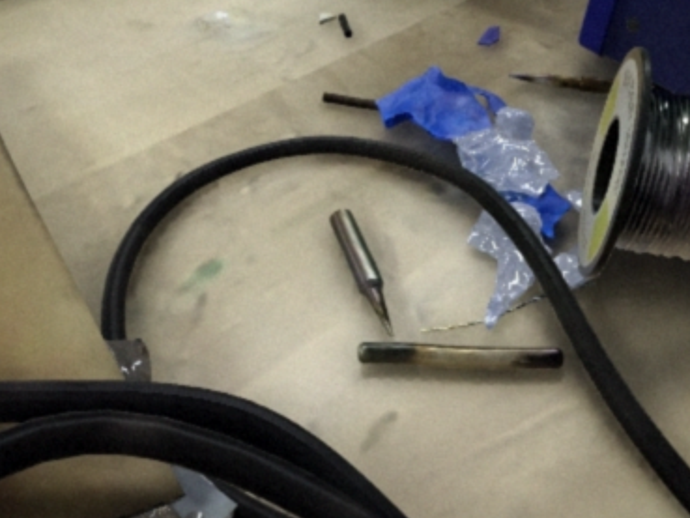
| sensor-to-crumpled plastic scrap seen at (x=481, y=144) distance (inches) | 8 |
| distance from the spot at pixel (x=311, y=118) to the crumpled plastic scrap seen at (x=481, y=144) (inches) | 2 |
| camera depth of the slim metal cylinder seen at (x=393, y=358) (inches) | 6 |
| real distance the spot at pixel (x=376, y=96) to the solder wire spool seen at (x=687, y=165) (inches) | 5 |
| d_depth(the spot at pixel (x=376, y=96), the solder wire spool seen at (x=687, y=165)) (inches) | 4 |
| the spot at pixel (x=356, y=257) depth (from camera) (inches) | 7 |
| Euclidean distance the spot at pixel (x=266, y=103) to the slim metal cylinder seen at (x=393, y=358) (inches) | 5 |
